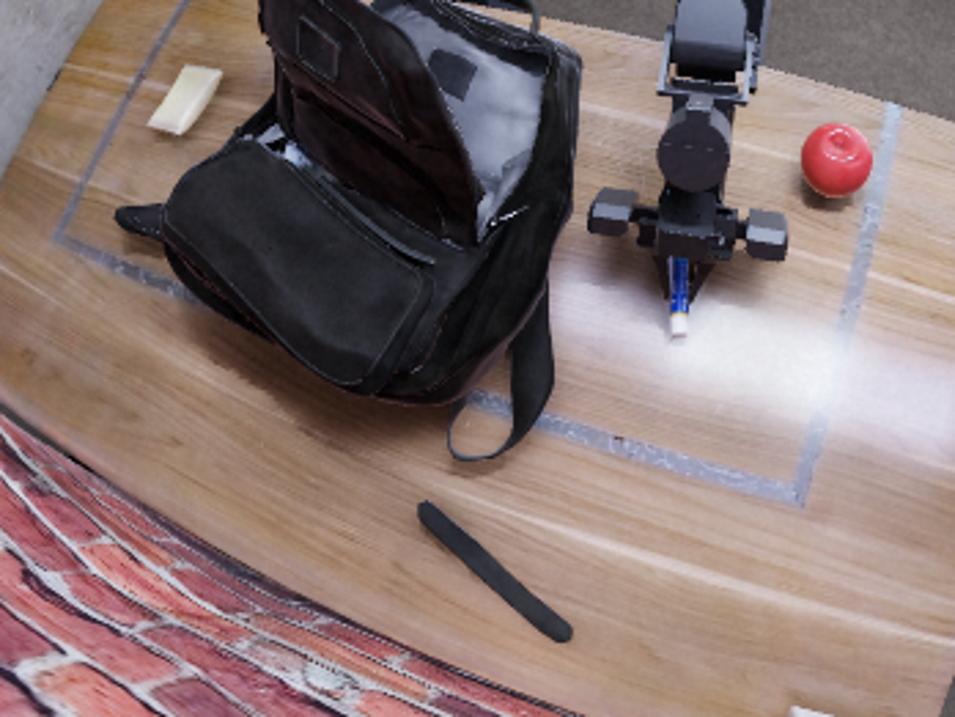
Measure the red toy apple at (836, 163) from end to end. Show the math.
Real span ≈ 7.5 cm
Endpoints: (836, 124), (836, 197)
Apparent span = 197 - 124 = 73 px
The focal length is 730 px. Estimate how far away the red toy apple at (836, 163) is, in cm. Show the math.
Depth = focal length * real span / apparent span = 730 * 7.5 / 73 = 75.0 cm
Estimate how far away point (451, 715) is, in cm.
53.7
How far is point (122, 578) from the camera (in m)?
0.514
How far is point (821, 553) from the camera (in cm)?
64.3
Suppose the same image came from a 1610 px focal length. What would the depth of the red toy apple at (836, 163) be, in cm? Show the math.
Depth = focal length * real span / apparent span = 1610 * 7.5 / 73 = 165.4 cm
